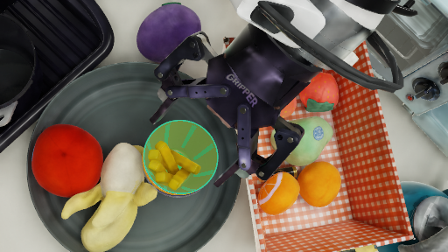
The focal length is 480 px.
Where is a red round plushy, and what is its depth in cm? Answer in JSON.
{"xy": [69, 173], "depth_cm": 50.8}
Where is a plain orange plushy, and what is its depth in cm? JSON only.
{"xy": [315, 179], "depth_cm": 59.3}
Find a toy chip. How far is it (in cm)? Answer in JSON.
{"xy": [180, 175], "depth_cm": 53.6}
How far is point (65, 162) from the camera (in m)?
0.504
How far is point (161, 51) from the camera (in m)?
0.591
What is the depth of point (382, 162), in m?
0.574
